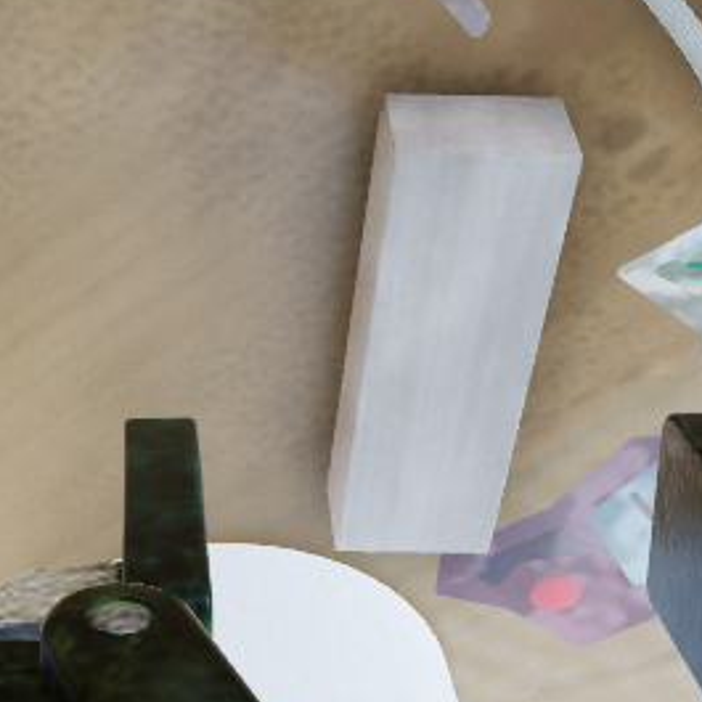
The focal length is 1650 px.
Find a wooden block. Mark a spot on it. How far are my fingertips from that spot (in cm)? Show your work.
Where the fingertips would meet: at (420, 491), depth: about 17.1 cm
Wooden block: at (435, 446), depth: about 24.6 cm
Forward = object depth - fingertip depth = 24.6 - 17.1 = 7.5 cm
Right of the fingertips: about 1.4 cm
Down from the fingertips: about -0.2 cm
Distance = sqrt(forward^2 + right^2 + down^2) = sqrt(7.5^2 + 1.4^2 + (-0.2)^2) = 7.6 cm
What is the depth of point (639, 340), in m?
0.253
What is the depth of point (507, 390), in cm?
23.9
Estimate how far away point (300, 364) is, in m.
0.255
